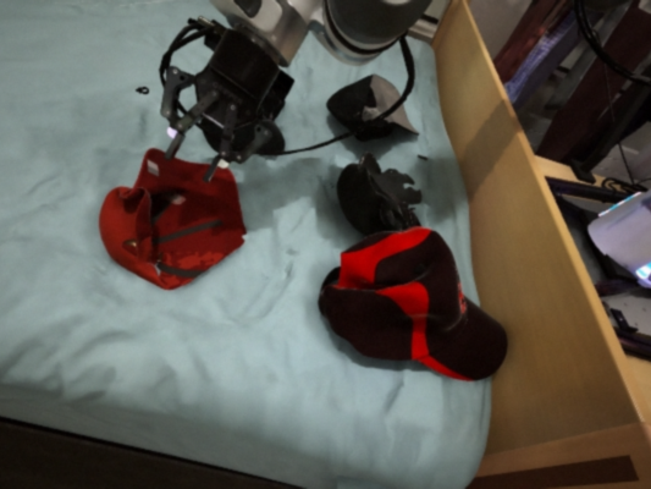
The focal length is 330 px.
Of pixel (495, 6) and the red cap at (191, 221), the camera is closer to the red cap at (191, 221).
The straight-line distance between the black cap at (386, 205) and pixel (342, 109) is 0.352 m.
The distance between the lens and the black cap at (386, 205) is 0.521 m.
Seen from the camera, pixel (131, 39) lies at a depth of 0.784 m.
The camera sees pixel (342, 109) at a depth of 0.763 m.
